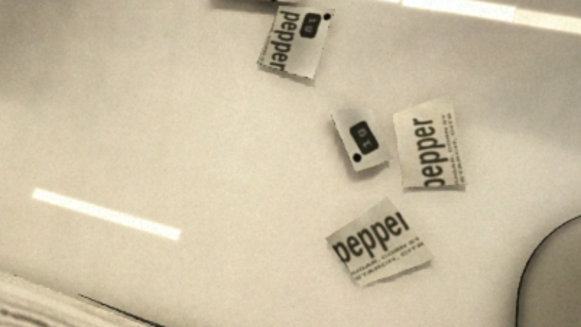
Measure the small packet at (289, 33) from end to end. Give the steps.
True size: about 2.2 cm
Edges: (270, 28), (323, 44)
Apparent size = sqrt((323 - 270)^2 + (44 - 28)^2) = 55 px
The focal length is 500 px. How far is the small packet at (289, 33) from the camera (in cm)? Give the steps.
Depth = focal length * true size / apparent size = 500 * 2.2 / 55 = 20.0 cm
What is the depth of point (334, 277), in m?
0.164
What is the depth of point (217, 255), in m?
0.172
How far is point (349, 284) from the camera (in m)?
0.163
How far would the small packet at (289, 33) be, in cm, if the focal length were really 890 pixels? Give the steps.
Depth = focal length * true size / apparent size = 890 * 2.2 / 55 = 35.6 cm
